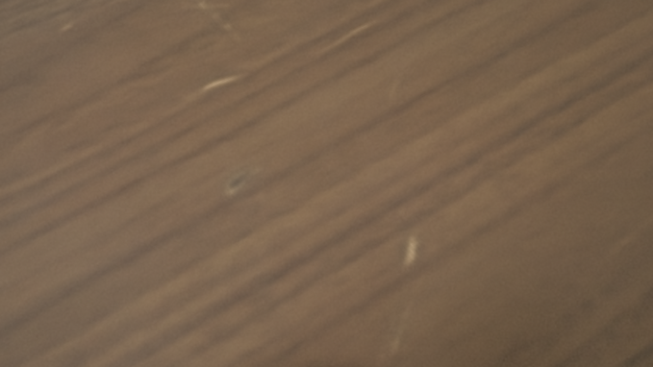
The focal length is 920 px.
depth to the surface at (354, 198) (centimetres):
17.7
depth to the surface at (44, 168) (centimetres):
17.7
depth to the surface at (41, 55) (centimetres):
19.1
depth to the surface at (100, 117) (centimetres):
18.4
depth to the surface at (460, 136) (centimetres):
18.6
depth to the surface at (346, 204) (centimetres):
17.6
